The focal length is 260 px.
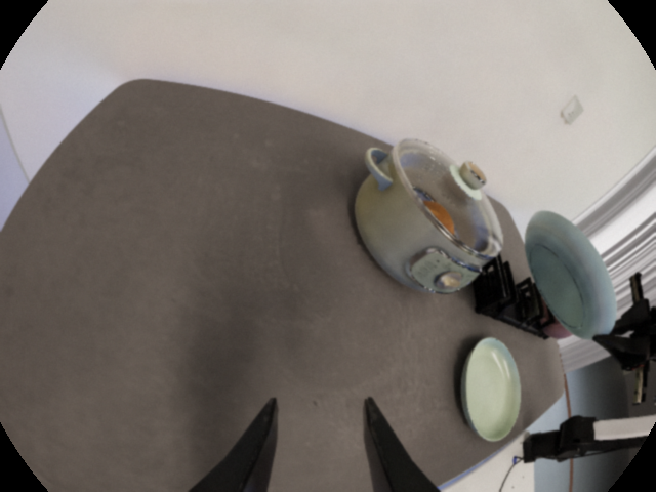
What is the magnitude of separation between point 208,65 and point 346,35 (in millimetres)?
312

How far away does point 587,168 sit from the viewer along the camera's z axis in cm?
67.2

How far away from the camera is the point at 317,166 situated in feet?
1.545

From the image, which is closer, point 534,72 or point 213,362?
point 213,362

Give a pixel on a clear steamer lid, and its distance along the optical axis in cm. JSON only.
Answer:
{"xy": [465, 221], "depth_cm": 29.8}

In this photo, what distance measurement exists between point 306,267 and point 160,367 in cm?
22.4

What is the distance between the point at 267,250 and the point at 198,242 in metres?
0.092

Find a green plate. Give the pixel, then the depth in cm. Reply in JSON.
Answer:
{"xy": [495, 388], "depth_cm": 36.4}

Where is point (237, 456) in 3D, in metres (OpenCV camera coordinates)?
(-0.031, 0.073, 0.064)

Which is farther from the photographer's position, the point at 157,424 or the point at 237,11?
the point at 237,11

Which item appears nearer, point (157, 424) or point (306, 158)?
point (157, 424)

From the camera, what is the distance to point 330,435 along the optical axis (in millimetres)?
238

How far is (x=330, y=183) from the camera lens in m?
0.459

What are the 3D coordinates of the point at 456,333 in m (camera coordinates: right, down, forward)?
(0.229, 0.156, 0.399)

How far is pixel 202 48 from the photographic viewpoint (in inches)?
15.62

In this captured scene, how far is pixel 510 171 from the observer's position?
738mm

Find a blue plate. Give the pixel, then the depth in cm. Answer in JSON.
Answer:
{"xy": [578, 292], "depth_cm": 18.0}

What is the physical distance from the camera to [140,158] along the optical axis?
0.315 m

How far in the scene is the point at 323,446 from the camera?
0.227 meters

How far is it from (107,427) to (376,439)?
271 millimetres
